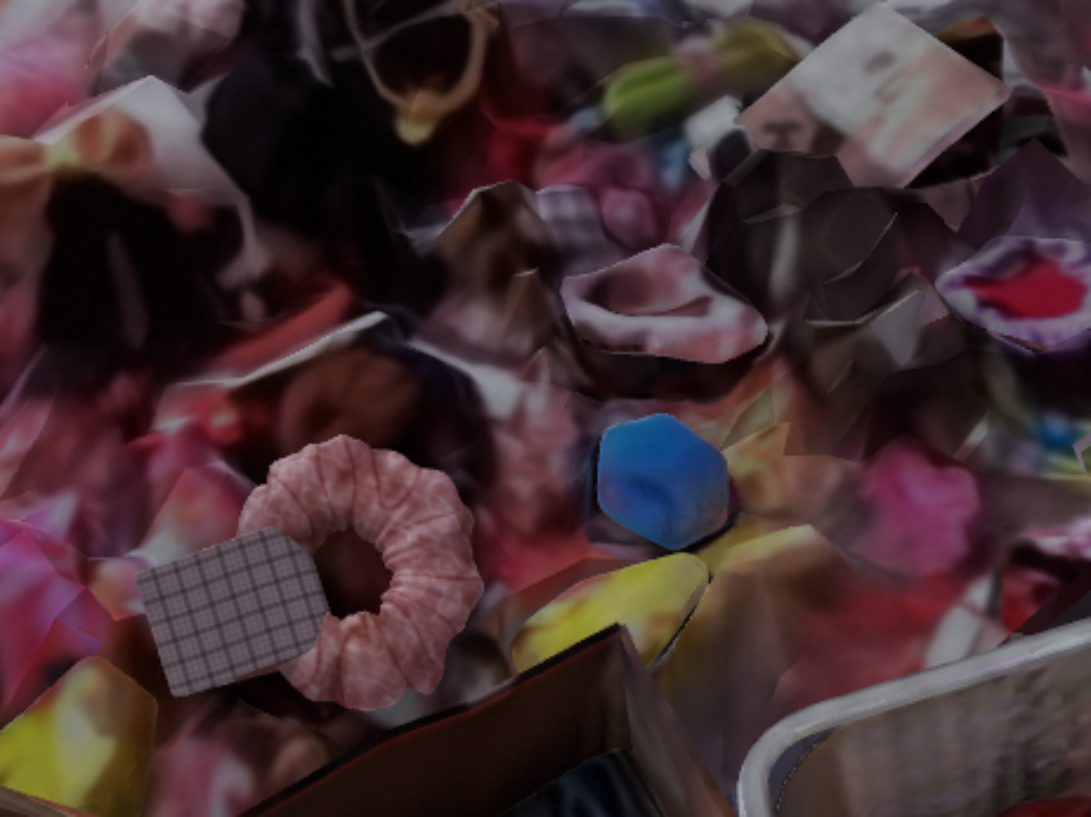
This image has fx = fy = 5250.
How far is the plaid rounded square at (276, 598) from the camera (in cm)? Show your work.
Real size ≈ 10.2 cm
Edge pixels: (153, 637), (469, 537)
Size in the image = √((469 − 153)² + (637 − 537)²) = 331 px
Depth = focal length × real size ÷ size in the image = 5250 × 10.2 ÷ 331 = 161.8 cm
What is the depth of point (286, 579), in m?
1.615
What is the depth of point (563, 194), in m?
1.704
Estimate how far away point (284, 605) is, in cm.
161.3
